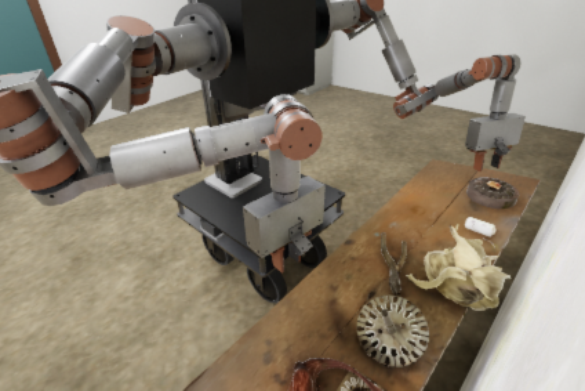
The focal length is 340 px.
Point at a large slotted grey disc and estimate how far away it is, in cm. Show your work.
Location: (389, 335)
Opposite edges: (369, 354), (417, 306)
Size in the image = √((417 − 369)² + (354 − 306)²) = 68 px
Actual size ≈ 14.0 cm
Depth = focal length × actual size ÷ size in the image = 340 × 14.0 ÷ 68 = 70.0 cm
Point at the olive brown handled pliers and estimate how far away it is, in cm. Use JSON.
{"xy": [395, 270], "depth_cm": 85.7}
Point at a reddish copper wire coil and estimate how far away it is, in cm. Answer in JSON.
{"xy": [301, 370], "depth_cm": 63.8}
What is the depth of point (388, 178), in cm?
211.1
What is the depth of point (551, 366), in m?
0.272
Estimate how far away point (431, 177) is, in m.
1.231
